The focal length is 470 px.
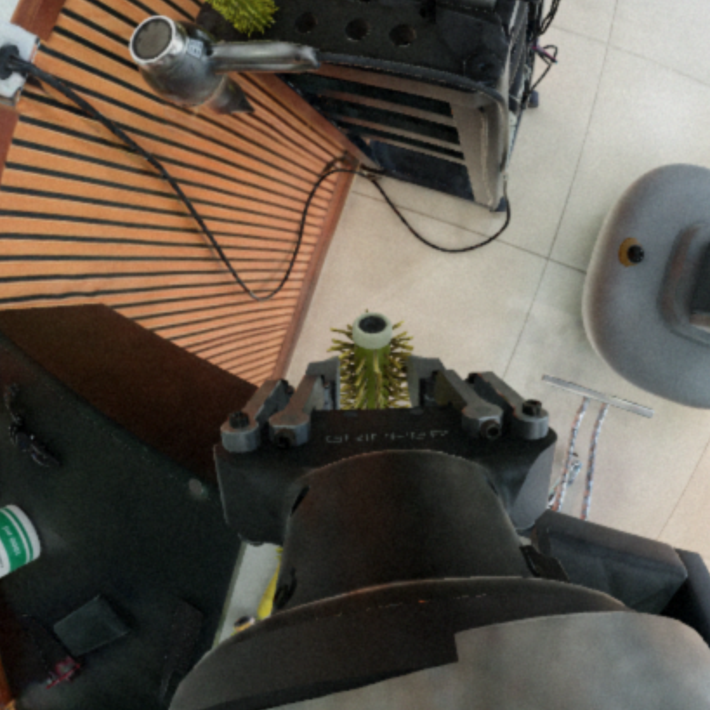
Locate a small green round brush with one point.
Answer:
(365,339)

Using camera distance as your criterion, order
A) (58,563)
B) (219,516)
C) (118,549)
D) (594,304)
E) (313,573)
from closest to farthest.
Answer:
(313,573) → (219,516) → (118,549) → (58,563) → (594,304)

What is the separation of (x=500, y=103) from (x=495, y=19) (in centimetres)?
8.7

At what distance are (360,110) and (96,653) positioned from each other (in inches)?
38.00

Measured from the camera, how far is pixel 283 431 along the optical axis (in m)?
0.118

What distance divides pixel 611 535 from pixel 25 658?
3.490 ft

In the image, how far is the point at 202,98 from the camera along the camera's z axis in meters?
0.445

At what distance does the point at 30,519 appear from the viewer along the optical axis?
1.436ft

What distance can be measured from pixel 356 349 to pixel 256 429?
9.9 centimetres

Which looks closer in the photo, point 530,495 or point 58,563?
point 530,495

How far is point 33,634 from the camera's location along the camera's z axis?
1.651 ft

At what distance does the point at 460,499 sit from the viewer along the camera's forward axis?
3.10 inches

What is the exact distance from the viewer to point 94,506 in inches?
15.42

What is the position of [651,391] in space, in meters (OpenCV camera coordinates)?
(0.682, 0.107, 0.944)

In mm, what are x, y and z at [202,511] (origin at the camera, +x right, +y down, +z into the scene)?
(-120, 127, 350)

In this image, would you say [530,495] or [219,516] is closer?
[530,495]

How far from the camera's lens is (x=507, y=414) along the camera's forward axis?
0.130 metres

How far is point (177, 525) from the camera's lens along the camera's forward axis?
0.361 metres
